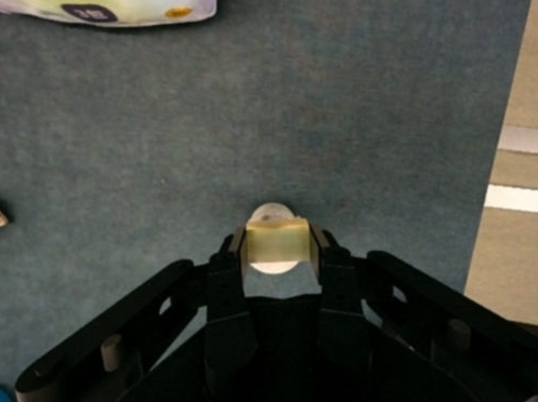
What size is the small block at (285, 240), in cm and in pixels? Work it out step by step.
Real size: about 4.0 cm
Endpoints: (246, 242), (309, 239)
Size in pixels = sqrt((309 - 246)^2 + (242 - 239)^2) = 63 px
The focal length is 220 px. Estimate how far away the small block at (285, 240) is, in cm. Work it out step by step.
Depth = focal length * real size / size in pixels = 220 * 4.0 / 63 = 14.0 cm
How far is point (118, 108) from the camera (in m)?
0.216
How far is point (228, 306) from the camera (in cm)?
6.8
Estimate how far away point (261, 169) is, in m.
0.224
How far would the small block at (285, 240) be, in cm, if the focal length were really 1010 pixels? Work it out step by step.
Depth = focal length * real size / size in pixels = 1010 * 4.0 / 63 = 64.1 cm
